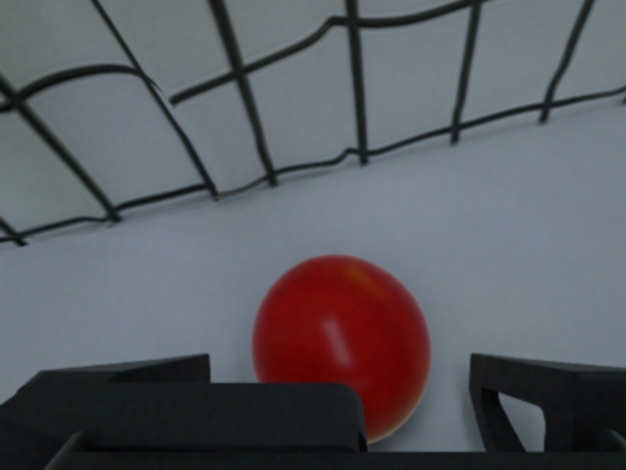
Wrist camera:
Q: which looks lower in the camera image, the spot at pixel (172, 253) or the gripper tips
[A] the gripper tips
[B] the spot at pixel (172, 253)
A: A
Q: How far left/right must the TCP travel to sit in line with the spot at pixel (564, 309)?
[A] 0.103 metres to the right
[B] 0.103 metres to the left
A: A
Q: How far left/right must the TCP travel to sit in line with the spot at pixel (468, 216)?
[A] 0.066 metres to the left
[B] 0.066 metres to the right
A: B
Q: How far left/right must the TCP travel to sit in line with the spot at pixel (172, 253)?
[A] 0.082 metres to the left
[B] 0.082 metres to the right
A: A
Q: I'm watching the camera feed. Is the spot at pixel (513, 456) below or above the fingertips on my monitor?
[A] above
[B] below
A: B
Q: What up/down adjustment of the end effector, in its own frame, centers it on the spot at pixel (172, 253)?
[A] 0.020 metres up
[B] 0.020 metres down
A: A
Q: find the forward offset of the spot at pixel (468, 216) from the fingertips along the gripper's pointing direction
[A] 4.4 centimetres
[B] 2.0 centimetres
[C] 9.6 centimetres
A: C
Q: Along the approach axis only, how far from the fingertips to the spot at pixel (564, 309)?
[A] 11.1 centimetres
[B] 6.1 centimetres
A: B
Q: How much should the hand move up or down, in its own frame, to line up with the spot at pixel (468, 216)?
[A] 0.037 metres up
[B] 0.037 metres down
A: A
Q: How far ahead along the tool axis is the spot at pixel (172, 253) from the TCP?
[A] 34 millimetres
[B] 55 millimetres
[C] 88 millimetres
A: C
